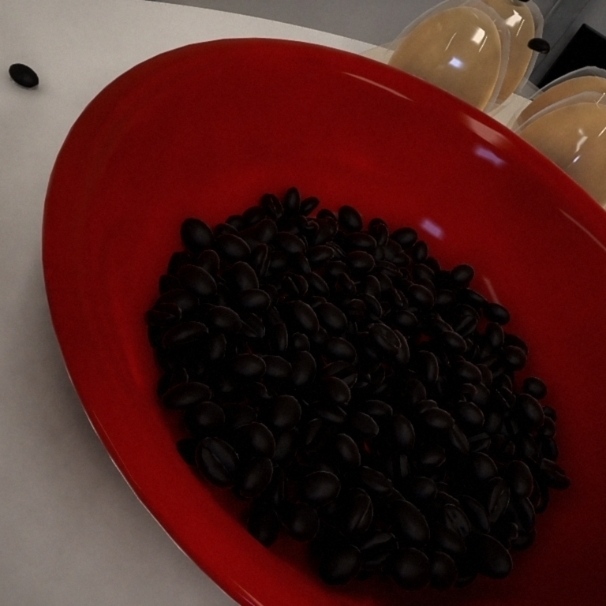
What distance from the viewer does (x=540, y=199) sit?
0.18 metres

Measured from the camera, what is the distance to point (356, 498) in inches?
4.71

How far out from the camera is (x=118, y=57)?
218mm

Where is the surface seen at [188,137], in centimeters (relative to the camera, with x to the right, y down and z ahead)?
(-2.8, -4.0, 14.5)

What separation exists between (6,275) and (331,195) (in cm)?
9.7

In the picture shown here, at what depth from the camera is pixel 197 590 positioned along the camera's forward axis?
0.12 meters

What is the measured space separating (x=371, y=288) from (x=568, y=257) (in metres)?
0.06

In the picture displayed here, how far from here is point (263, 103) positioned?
0.16 meters

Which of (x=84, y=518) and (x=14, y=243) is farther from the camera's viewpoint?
(x=14, y=243)

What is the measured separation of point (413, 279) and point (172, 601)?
12.0 cm

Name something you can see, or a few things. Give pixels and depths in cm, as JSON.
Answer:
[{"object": "coffee bean", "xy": [334, 390], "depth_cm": 13.2}]

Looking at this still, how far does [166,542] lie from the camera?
0.414 ft

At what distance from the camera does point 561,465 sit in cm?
15.9

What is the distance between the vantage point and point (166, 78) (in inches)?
5.21

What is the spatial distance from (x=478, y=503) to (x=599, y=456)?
0.142 ft

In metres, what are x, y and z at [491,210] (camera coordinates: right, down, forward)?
(0.061, -0.030, 0.190)

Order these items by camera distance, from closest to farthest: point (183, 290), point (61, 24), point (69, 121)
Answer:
point (183, 290) < point (69, 121) < point (61, 24)

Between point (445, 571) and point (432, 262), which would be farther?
point (432, 262)
